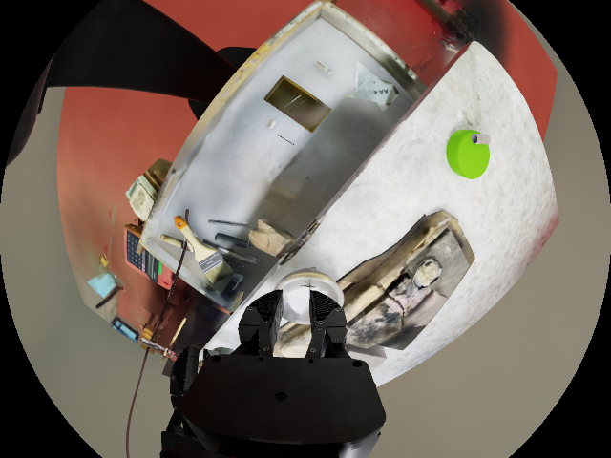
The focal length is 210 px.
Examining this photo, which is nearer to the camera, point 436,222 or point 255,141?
point 436,222

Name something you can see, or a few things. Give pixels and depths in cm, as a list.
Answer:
- cream paint brush (206, 259): 51.0 cm
- wooden block (266, 237): 30.0 cm
- cracked slab (379, 316): 26.6 cm

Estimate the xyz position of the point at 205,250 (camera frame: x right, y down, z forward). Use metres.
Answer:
(-0.257, 0.055, 0.502)

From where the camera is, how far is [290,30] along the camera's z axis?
0.28 meters

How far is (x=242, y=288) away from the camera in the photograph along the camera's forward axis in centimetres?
59.1

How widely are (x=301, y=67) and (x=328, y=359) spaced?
474mm

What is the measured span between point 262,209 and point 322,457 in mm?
472

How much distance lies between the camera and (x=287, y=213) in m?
0.49

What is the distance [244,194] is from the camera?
468mm

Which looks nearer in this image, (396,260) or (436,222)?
(436,222)

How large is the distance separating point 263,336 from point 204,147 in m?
0.44

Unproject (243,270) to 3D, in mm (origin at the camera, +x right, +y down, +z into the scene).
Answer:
(-171, 115, 561)

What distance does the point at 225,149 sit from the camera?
422 mm

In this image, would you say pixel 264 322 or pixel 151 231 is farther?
pixel 151 231

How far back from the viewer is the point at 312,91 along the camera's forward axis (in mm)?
370

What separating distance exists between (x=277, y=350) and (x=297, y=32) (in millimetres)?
647

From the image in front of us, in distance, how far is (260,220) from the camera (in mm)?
300

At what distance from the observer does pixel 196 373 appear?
20.3cm
